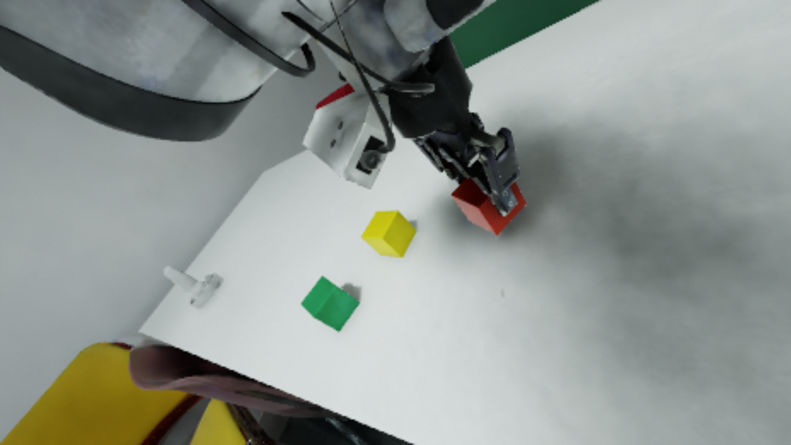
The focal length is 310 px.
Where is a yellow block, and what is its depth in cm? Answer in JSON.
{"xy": [391, 232], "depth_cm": 42.1}
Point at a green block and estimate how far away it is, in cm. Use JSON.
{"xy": [328, 307], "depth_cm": 40.3}
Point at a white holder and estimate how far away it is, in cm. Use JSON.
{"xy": [176, 277], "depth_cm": 75.4}
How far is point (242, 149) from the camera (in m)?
1.391
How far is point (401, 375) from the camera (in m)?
0.324
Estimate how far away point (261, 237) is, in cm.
84.6
